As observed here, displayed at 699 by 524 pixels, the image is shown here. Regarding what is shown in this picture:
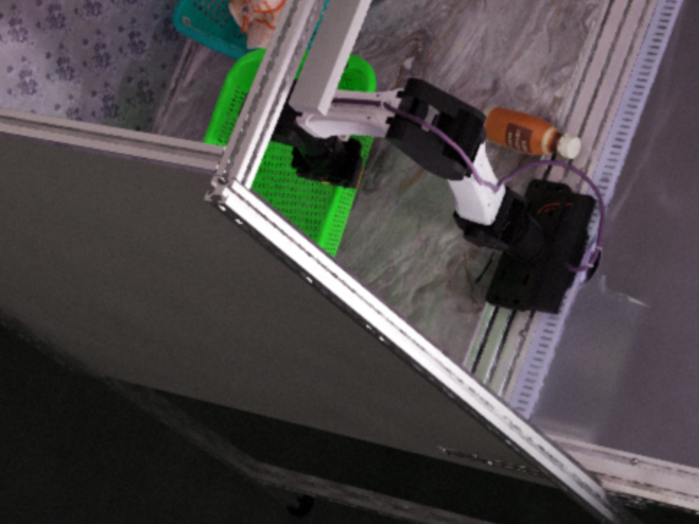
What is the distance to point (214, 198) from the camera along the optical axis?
285.9 centimetres

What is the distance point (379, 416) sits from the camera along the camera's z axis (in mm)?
3749

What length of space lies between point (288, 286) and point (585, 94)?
867 millimetres

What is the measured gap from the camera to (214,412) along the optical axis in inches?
196.86

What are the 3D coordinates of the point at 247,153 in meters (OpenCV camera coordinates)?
(-0.110, -0.117, 2.858)

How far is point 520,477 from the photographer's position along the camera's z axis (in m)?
3.784

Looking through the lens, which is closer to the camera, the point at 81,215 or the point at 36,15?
the point at 81,215

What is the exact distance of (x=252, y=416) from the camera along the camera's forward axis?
4.954 metres

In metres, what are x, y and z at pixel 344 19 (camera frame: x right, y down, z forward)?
(-0.006, -0.271, 2.943)

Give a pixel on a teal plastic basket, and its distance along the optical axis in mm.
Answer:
(188, 22), 4243 mm

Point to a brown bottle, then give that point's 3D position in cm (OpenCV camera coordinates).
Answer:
[529,133], at (26.3, -18.8, 386.9)

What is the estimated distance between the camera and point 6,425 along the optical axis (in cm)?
523.5

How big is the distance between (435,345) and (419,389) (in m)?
0.251

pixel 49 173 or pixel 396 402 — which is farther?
pixel 396 402

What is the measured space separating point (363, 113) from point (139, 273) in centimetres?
36.8

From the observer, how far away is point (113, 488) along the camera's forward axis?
5042mm

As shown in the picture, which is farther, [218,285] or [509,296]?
[509,296]

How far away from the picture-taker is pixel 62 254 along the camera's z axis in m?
3.513

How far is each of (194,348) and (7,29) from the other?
611mm
